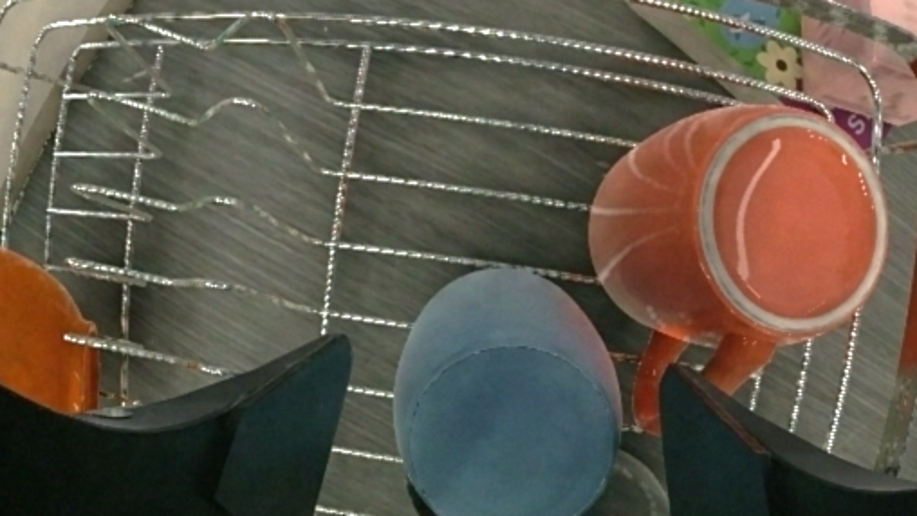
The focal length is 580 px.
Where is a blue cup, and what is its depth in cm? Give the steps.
Location: (504, 387)
Endpoints: (393, 405), (620, 405)
Apparent span = 620 - 393 = 227 px
Real span: about 5.6 cm
Distance = focal length * real span / apparent span = 580 * 5.6 / 227 = 14.3 cm
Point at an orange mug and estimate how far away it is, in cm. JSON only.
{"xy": [784, 219], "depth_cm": 13.5}
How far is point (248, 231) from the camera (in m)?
0.263
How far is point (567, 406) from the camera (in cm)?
13.4
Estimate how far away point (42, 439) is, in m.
0.044
